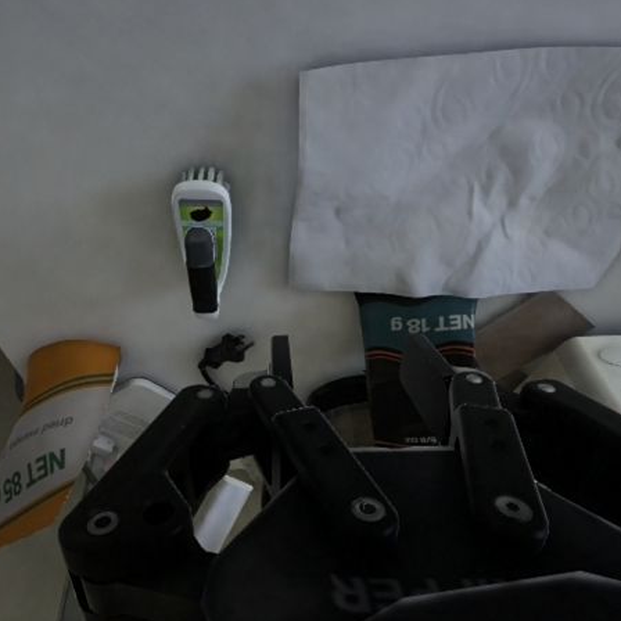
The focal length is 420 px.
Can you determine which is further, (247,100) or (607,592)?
(247,100)

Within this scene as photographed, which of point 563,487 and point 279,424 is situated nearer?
point 279,424

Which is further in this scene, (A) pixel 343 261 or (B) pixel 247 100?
(A) pixel 343 261

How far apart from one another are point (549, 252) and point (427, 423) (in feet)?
0.932

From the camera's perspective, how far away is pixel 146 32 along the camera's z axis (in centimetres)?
23.7

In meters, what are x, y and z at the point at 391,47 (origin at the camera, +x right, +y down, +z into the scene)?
(0.042, -0.146, 0.259)

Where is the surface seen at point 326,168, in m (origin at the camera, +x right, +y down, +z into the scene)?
(0.007, -0.086, 0.276)

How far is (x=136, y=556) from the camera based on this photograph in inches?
2.69

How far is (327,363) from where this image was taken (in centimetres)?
48.0

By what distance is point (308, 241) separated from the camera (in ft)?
1.101

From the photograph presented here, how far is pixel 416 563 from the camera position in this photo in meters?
0.069

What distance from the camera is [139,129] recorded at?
27.2 cm

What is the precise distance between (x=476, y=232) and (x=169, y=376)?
0.345 m

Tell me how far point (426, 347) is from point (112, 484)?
114mm

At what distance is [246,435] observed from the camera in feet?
0.389

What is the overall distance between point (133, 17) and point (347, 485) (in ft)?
0.862

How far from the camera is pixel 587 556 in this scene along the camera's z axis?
0.073 metres
